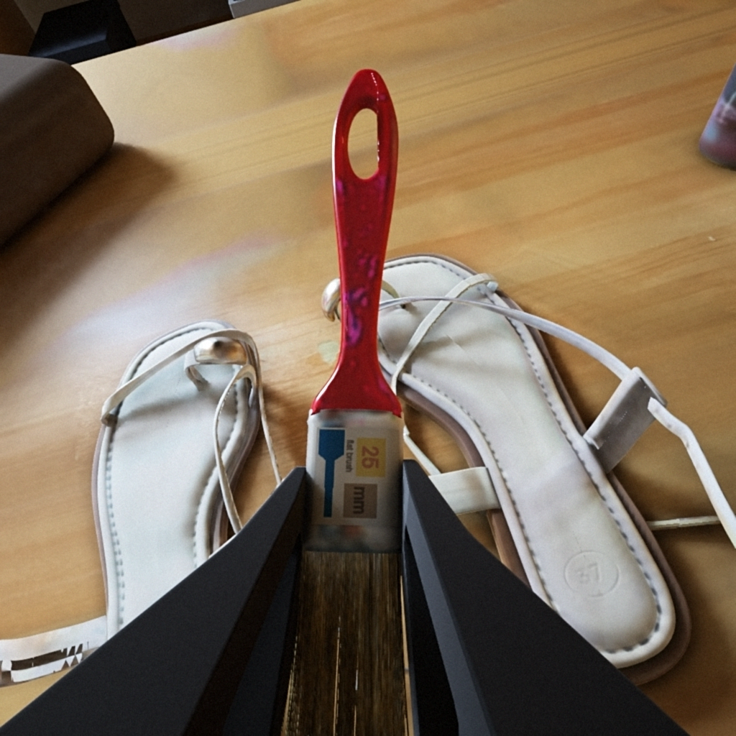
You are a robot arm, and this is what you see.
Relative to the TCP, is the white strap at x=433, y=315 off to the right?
yes
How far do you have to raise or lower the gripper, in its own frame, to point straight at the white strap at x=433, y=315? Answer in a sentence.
Shift 3.0 centimeters down.
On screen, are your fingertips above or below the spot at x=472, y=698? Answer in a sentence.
In the image, the fingertips are above the spot at x=472, y=698.
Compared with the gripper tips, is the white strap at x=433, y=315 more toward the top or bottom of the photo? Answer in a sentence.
The white strap at x=433, y=315 is nearer the top of the photo than the gripper tips.
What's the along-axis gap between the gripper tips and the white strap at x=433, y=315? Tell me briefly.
The white strap at x=433, y=315: 16.3 centimeters.
